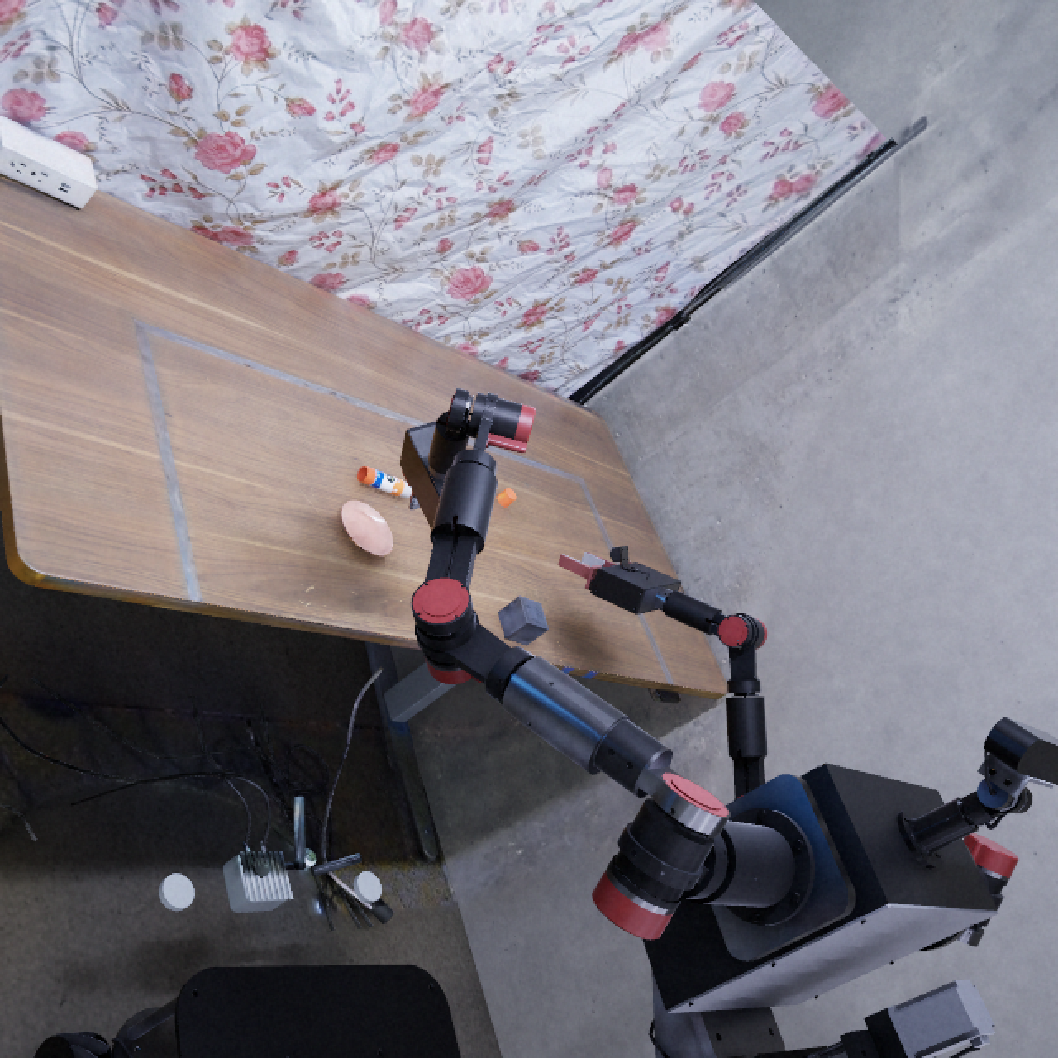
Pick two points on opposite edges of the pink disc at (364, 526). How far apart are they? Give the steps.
Actual size ≈ 9.7 cm
Endpoints: (343, 505), (390, 552)
Apparent size = √((390 − 343)² + (552 − 505)²) = 66 px
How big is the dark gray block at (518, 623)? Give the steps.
Actual size ≈ 7.8 cm
Endpoints: (504, 634), (541, 607)
Apparent size = √((541 − 504)² + (634 − 607)²) = 46 px
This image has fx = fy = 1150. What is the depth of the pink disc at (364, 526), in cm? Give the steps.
Distance from the camera = focal length × actual size / apparent size = 1150 × 9.7 / 66 = 169.0 cm
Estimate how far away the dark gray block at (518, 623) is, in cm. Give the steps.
Distance from the camera = focal length × actual size / apparent size = 1150 × 7.8 / 46 = 195.0 cm
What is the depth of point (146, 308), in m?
1.646
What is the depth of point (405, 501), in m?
1.851
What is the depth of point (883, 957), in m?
1.382
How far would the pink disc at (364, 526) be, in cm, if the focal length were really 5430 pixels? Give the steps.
Distance from the camera = focal length × actual size / apparent size = 5430 × 9.7 / 66 = 798.0 cm
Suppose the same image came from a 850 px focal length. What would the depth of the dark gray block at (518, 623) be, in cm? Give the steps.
Distance from the camera = focal length × actual size / apparent size = 850 × 7.8 / 46 = 144.1 cm
